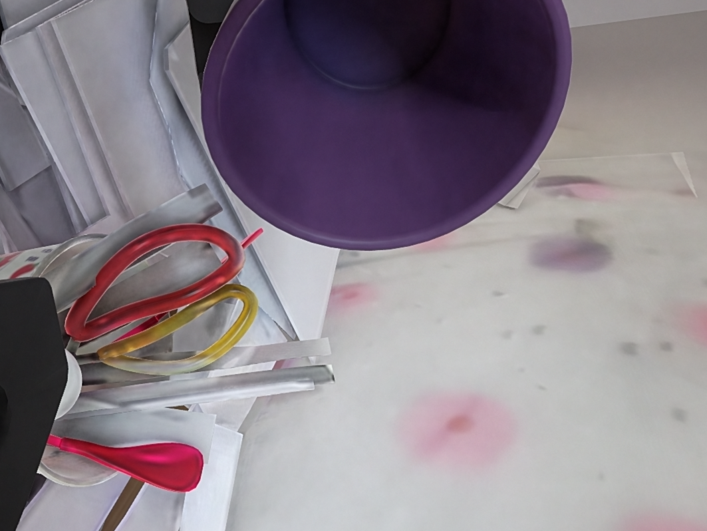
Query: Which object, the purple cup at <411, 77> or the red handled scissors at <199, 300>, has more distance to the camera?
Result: red handled scissors
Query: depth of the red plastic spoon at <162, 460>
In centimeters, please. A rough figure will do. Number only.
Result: 33
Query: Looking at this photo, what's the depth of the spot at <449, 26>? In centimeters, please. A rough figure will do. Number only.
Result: 17
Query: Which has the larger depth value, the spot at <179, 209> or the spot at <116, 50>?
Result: spot at <116, 50>
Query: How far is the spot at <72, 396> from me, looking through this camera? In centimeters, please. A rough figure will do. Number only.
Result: 30
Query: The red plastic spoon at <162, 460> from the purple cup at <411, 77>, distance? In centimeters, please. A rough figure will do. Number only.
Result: 24
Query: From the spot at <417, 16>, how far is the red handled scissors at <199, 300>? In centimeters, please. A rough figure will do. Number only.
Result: 23
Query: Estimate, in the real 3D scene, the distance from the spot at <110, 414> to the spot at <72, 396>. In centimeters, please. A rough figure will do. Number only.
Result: 4
